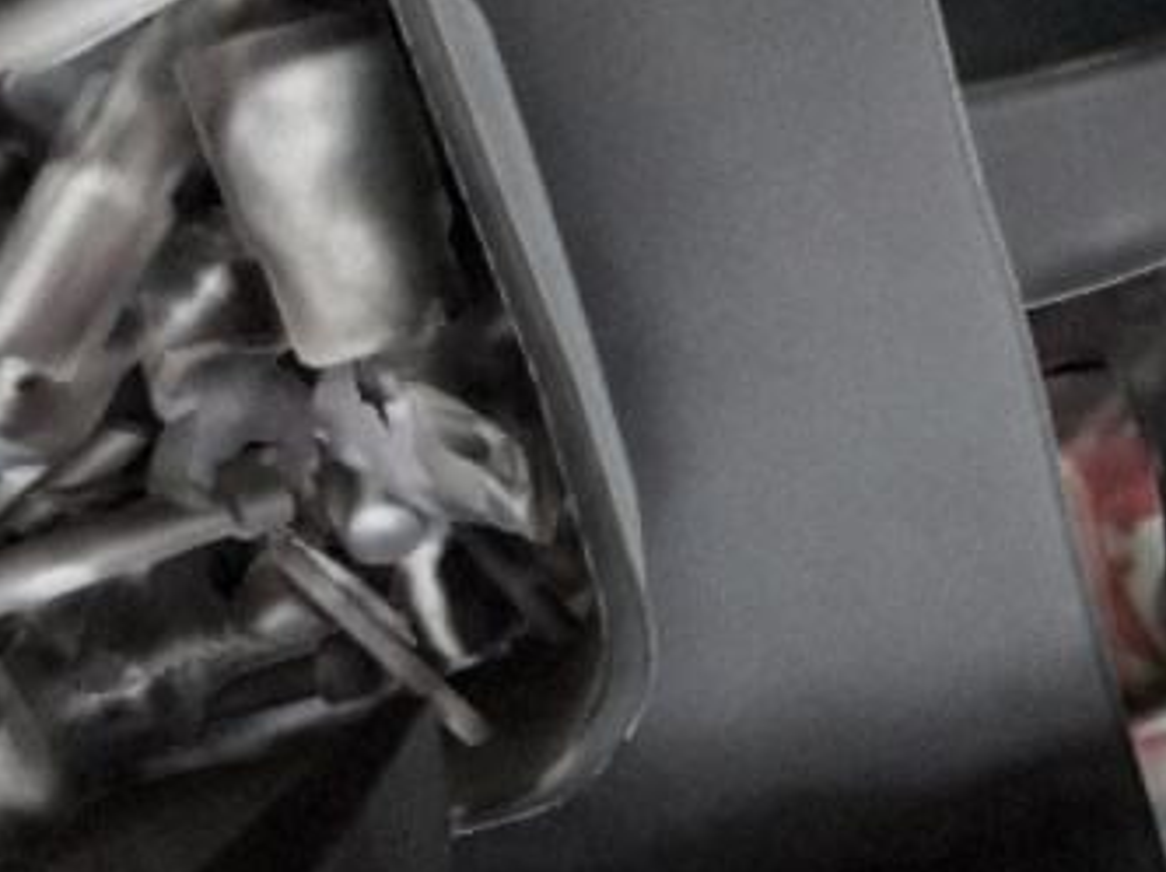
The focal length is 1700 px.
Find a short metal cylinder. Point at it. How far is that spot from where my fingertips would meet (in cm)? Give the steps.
Where the fingertips would meet: at (811, 754), depth ≈ 11.3 cm
Short metal cylinder: at (351, 180), depth ≈ 17.9 cm
Ahead = object depth - fingertip depth = 17.9 - 11.3 = 6.6 cm
Right of the fingertips ≈ -4.9 cm
Down from the fingertips ≈ -3.9 cm
Total distance = √(ahead² + right² + down²) = √(6.6² + (-4.9)² + (-3.9)²) = 9.1 cm
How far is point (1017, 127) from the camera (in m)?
0.269
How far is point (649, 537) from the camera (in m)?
0.224
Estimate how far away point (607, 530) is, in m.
0.168
